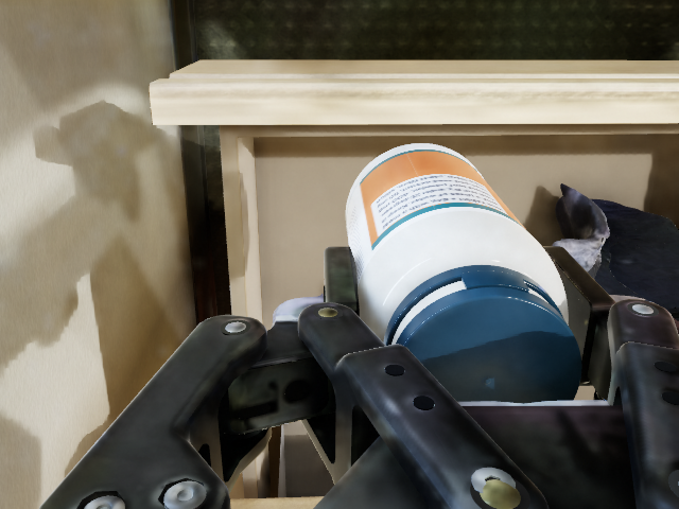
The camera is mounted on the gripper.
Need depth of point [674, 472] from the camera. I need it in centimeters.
roughly 7.8 cm
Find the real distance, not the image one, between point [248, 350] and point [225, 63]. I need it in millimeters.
roughly 291 mm
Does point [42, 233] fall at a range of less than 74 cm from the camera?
yes
